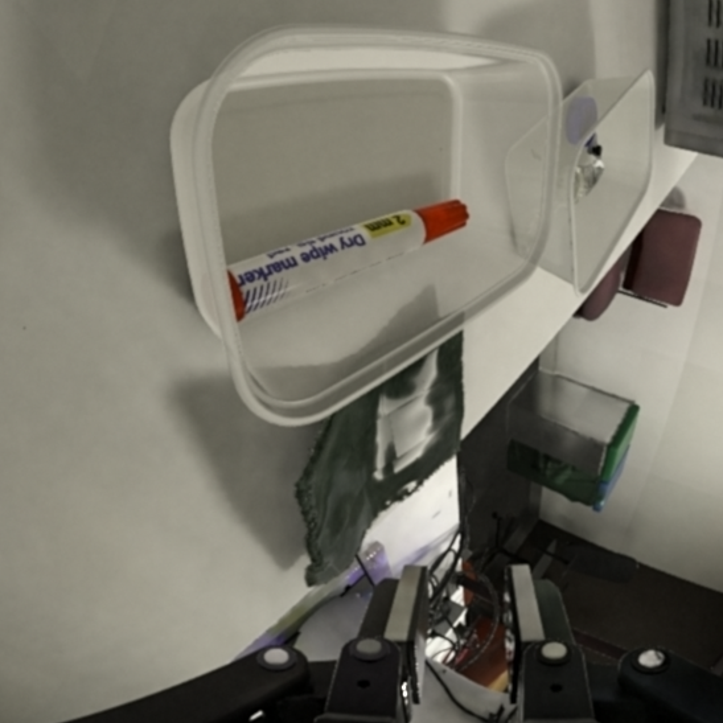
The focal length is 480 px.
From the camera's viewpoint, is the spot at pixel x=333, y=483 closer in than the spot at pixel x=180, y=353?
nope
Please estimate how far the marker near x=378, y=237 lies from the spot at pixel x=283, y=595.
approximately 8.3 inches
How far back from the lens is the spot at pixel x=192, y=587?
approximately 8.2 inches
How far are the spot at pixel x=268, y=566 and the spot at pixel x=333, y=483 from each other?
approximately 2.7 inches
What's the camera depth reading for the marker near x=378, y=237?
approximately 7.3 inches
